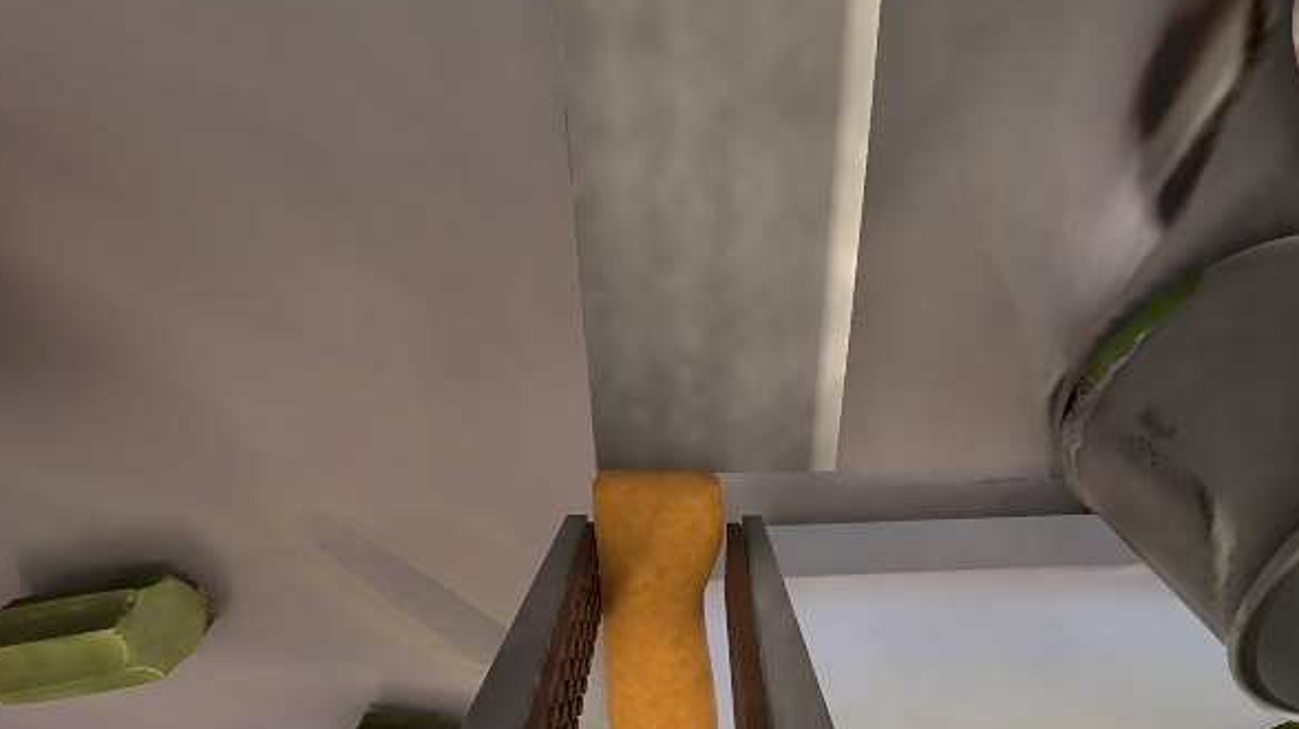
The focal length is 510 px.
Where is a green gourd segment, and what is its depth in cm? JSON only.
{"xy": [29, 635], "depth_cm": 18.6}
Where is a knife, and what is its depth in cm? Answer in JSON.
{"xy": [701, 255], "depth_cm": 8.2}
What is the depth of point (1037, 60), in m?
0.13
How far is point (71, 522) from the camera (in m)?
0.20
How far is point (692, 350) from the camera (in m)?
0.09
